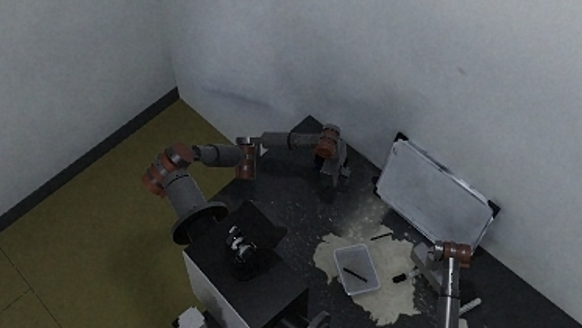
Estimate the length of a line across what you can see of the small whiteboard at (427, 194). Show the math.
Physical size ≈ 39.5 cm
Edges: (385, 163), (483, 237)
Size in pixels = sqrt((483 - 385)^2 + (237 - 163)^2) = 123 px
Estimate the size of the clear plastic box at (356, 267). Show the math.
Physical size ≈ 15.1 cm
Edges: (349, 246), (364, 291)
Size in pixels = sqrt((364 - 349)^2 + (291 - 246)^2) = 47 px
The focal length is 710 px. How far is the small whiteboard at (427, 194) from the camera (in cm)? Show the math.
Depth = focal length * physical size / size in pixels = 710 * 39.5 / 123 = 228.0 cm
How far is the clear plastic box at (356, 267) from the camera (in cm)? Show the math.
Depth = focal length * physical size / size in pixels = 710 * 15.1 / 47 = 228.1 cm
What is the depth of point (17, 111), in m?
3.085
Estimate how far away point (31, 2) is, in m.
2.795
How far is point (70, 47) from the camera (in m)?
3.090
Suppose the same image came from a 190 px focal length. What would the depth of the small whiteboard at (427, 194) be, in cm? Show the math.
Depth = focal length * physical size / size in pixels = 190 * 39.5 / 123 = 61.0 cm
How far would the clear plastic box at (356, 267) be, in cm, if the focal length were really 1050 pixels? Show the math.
Depth = focal length * physical size / size in pixels = 1050 * 15.1 / 47 = 337.3 cm
